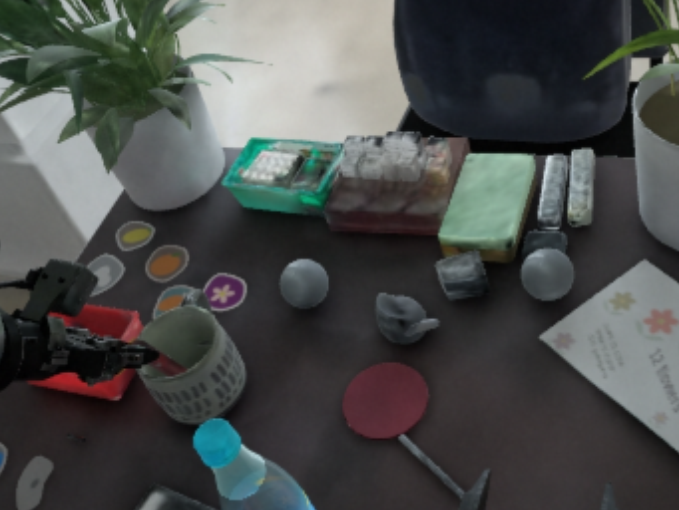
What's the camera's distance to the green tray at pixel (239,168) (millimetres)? From the viewpoint of this photo, the green tray at pixel (239,168) is 1123 millimetres away.
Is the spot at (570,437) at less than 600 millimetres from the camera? No.
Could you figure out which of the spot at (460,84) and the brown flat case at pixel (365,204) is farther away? Of the spot at (460,84) and the brown flat case at pixel (365,204), the more distant from the viewpoint is the spot at (460,84).
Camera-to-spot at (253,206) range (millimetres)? In camera coordinates, the spot at (253,206) has a depth of 1120 millimetres.
